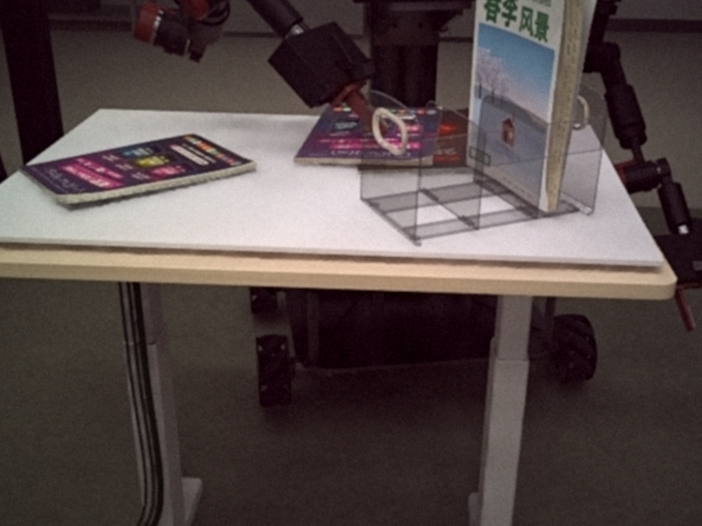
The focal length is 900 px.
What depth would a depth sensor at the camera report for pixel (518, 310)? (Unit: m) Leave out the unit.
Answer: 1.24
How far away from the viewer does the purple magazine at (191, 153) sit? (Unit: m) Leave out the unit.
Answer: 1.22
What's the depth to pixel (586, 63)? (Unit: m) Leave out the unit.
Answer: 1.73
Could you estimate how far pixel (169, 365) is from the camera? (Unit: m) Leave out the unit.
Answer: 1.39
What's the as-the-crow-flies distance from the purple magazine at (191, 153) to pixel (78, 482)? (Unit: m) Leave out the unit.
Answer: 0.76
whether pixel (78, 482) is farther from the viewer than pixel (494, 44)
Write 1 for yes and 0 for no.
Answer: 1
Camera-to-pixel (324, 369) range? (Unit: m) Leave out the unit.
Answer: 1.77
